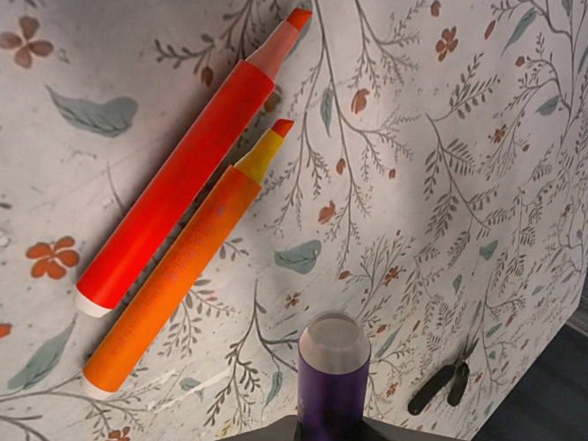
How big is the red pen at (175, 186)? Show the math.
Real size ≈ 12.3 cm
Edges: (84, 311), (305, 9)
Apparent size = √((305 - 84)² + (311 - 9)²) = 374 px
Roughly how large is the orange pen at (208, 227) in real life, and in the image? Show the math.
Real size ≈ 12.2 cm
Edges: (88, 395), (287, 119)
Apparent size = √((287 - 88)² + (395 - 119)²) = 340 px
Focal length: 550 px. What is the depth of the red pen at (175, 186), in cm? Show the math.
Depth = focal length · real size / apparent size = 550 · 12.3 / 374 = 18.1 cm
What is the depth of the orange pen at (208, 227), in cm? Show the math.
Depth = focal length · real size / apparent size = 550 · 12.2 / 340 = 19.7 cm
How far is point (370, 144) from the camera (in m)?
0.263
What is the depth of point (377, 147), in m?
0.268
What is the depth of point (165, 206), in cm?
17.7
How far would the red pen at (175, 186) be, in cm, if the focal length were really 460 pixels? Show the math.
Depth = focal length · real size / apparent size = 460 · 12.3 / 374 = 15.1 cm
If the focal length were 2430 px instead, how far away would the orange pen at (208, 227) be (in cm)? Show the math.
Depth = focal length · real size / apparent size = 2430 · 12.2 / 340 = 87.2 cm
